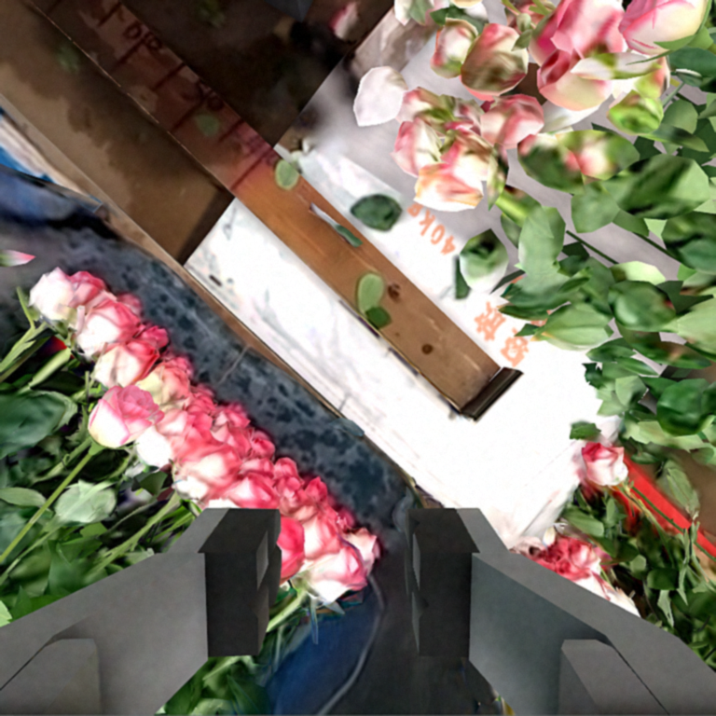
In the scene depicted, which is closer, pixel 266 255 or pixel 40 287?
pixel 40 287

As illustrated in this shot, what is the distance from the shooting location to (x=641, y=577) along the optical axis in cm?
45.3

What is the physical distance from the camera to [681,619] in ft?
1.489

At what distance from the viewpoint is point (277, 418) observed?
381mm

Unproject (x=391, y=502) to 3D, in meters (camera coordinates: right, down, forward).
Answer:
(0.036, 0.156, 0.377)

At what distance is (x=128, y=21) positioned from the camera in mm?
422

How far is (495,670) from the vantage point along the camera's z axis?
0.052 m

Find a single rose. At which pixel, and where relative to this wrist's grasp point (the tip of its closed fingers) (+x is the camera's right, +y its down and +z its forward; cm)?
(594, 453), offset (30.4, 8.4, 37.2)

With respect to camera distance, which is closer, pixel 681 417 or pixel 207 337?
pixel 207 337

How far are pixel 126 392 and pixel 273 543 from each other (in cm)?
25.5

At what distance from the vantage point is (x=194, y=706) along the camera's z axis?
12.00 inches

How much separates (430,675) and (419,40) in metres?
0.612

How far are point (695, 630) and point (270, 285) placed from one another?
0.697 m

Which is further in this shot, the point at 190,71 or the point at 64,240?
the point at 190,71

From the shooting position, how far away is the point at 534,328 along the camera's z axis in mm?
447

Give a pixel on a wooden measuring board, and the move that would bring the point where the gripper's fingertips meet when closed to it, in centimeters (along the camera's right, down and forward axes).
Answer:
(243, 158), offset (-13.7, -28.4, 35.6)

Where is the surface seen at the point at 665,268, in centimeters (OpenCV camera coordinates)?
(39.9, -11.7, 45.6)

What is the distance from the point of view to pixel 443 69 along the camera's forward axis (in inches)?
14.26

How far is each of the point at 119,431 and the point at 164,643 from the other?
0.245 metres
